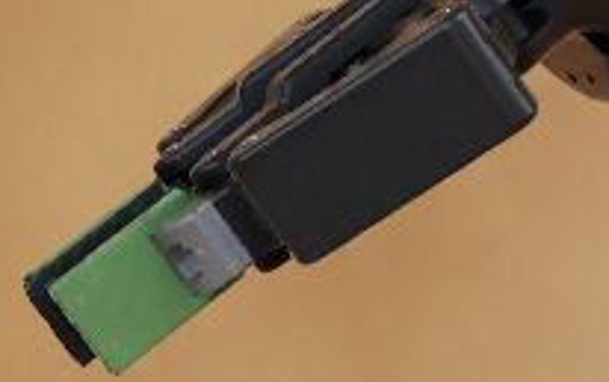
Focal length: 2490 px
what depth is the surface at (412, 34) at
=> The distance from the camera to the surface at (412, 34) comes out to 49.1 cm.
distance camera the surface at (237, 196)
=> The surface at (237, 196) has a depth from the camera of 50.8 cm.
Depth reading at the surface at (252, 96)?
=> From where the picture was taken, the surface at (252, 96) is about 55.4 cm away.
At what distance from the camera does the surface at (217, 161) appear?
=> The surface at (217, 161) is at a depth of 51.5 cm.
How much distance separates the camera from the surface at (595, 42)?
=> The surface at (595, 42) lies at roughly 53.6 cm from the camera.
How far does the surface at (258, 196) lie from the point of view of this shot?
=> The camera depth at the surface at (258, 196) is 49.9 cm.
